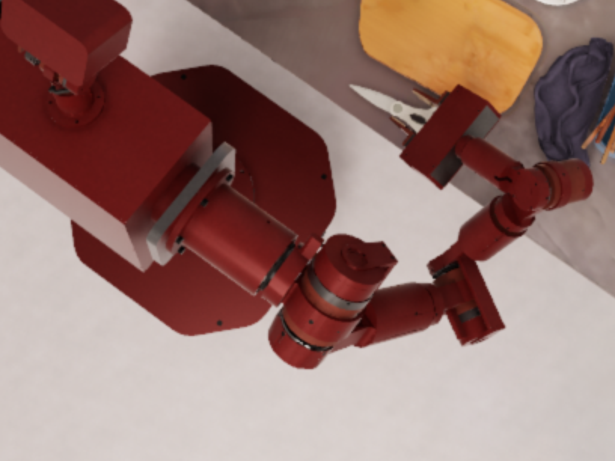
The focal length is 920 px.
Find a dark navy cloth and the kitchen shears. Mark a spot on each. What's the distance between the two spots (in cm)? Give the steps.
Dark navy cloth: pixel (575, 73), depth ≈ 151.0 cm
Kitchen shears: pixel (398, 109), depth ≈ 149.7 cm
Difference across the image ≈ 29.5 cm
Depth difference = 151.0 - 149.7 = 1.3 cm
Total distance = √(difference across the image² + depth difference²) = √(29.5² + 1.3²) = 29.5 cm
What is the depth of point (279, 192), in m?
2.163
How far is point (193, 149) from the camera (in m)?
1.145
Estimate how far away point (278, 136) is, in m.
2.179
